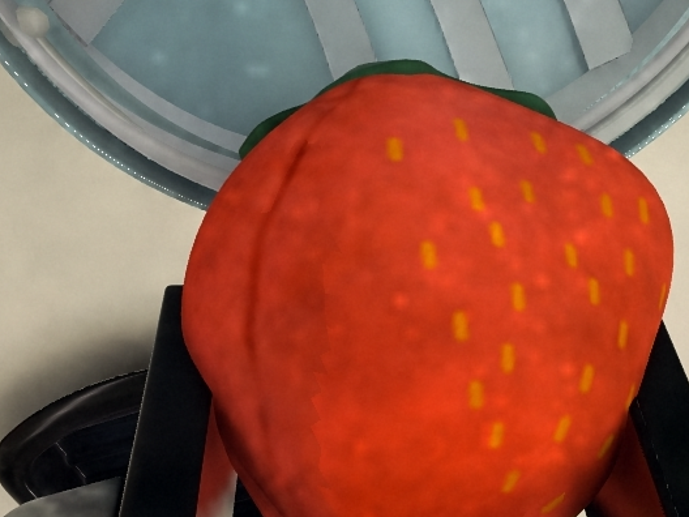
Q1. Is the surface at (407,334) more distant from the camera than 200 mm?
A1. no

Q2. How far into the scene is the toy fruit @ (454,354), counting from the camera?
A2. approx. 8.6 cm

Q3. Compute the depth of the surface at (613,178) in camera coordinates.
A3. approx. 9.9 cm

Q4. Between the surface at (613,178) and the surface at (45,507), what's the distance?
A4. approx. 6.2 cm

